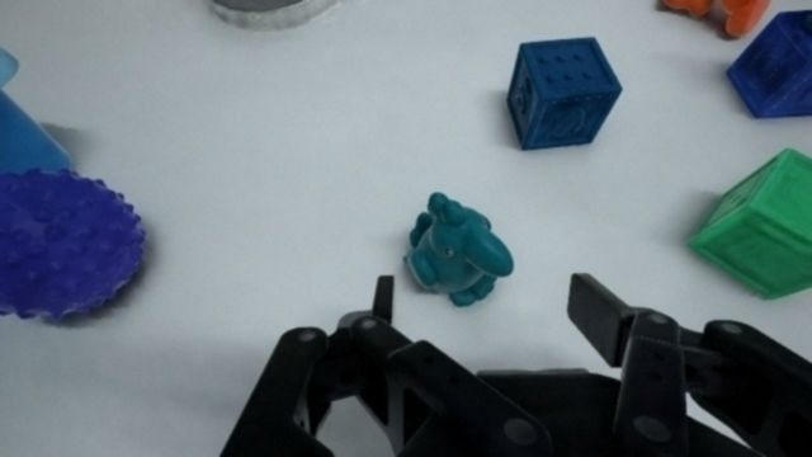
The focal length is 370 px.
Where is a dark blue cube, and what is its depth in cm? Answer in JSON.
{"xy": [582, 93], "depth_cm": 23.6}
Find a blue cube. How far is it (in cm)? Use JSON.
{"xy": [787, 74], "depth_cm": 26.2}
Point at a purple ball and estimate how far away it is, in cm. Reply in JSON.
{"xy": [70, 226], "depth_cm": 19.1}
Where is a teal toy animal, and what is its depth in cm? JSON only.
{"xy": [475, 260], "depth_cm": 18.3}
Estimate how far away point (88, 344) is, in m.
0.230
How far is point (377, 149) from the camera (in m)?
0.291
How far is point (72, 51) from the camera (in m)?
0.363
